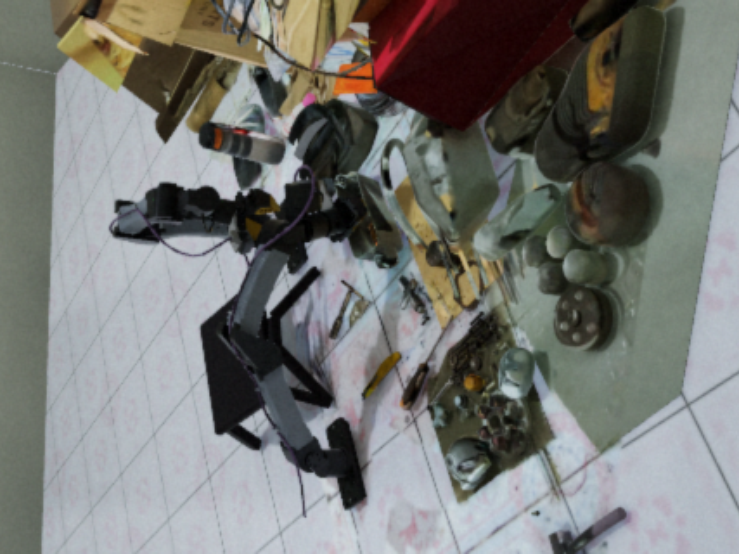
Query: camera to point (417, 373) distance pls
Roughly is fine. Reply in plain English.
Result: Looking through the camera, point (417, 373) is about 2.0 m away.
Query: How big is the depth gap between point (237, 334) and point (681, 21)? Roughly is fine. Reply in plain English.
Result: The depth gap between point (681, 21) and the farther point (237, 334) is 0.4 m.
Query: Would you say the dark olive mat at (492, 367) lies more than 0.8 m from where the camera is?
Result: Yes
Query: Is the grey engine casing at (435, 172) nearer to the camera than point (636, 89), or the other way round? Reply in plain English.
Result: Out of point (636, 89) and the grey engine casing at (435, 172), closest to the camera is point (636, 89).
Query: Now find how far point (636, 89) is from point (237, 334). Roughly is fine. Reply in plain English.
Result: The segment joining point (237, 334) and point (636, 89) has a length of 0.9 m.
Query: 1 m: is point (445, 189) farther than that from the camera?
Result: Yes
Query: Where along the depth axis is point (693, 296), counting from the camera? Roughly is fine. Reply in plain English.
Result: Point (693, 296) is at a depth of 1.5 m.
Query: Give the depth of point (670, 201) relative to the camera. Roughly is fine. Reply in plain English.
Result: The estimated depth of point (670, 201) from the camera is 1.6 m.
